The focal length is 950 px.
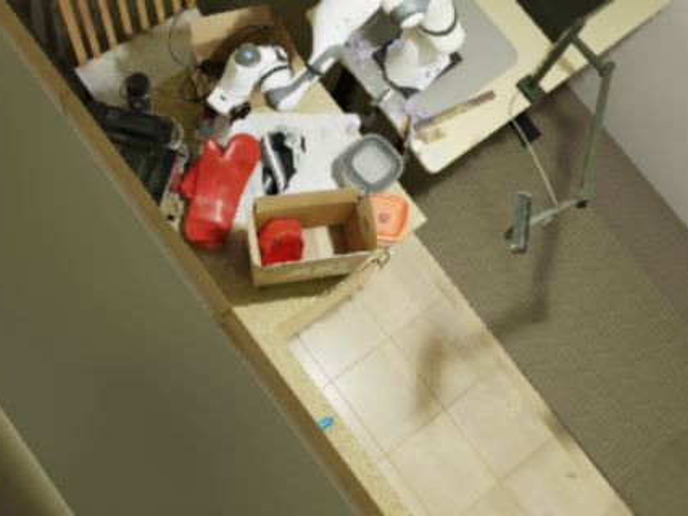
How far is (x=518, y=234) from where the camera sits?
8.017 ft

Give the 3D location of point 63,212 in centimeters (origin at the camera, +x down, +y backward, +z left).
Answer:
(-6.3, -130.1, 38.5)

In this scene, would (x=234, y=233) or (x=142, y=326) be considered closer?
(x=142, y=326)

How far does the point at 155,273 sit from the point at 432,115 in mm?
1928

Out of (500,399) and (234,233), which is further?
(500,399)

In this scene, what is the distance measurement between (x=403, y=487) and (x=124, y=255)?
100.25 inches

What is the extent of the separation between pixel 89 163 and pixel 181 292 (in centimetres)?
22.6

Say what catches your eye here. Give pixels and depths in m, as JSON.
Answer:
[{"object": "wooden chair", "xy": [68, 23], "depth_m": 2.988}, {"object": "brown cardboard box", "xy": [327, 237], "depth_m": 2.942}]

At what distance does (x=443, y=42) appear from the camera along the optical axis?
8.833 feet

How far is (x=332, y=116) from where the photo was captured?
10.071 ft

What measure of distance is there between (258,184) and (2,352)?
1771 mm

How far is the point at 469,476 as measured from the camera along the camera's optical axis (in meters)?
3.679

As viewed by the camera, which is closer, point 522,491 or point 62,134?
point 62,134

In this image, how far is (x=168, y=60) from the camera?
3243mm

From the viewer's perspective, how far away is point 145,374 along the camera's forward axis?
4.119 feet

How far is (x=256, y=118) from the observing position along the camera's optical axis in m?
3.026

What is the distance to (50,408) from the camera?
1224 millimetres

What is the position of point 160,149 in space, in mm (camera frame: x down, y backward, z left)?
(-302, -2631, 510)
